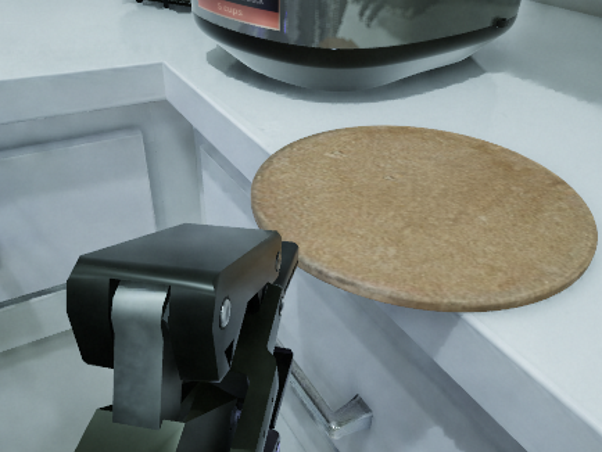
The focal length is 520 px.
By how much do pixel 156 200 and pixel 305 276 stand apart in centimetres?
28.9

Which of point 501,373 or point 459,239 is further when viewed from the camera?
point 459,239

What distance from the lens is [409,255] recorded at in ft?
0.782

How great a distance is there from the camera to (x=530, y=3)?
2.683 ft

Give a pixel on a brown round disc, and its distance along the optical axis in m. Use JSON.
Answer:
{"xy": [518, 223], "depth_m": 0.264}

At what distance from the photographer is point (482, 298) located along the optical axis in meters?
0.215

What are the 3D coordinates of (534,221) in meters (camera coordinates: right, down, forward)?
(0.122, -0.003, 0.266)

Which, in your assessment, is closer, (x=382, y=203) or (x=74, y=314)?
(x=74, y=314)

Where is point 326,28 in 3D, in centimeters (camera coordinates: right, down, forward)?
(1.8, -14.0, 37.0)

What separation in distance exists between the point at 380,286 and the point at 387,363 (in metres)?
0.115

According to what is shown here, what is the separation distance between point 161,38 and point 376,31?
27.5 centimetres

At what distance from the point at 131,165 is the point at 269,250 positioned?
1.505 ft

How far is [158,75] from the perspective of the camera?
1.621ft

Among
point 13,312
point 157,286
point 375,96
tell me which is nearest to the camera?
point 157,286

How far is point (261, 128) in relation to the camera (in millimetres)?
369

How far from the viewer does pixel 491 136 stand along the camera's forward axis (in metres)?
0.371

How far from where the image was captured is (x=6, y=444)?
0.659 m

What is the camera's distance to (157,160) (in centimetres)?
58.4
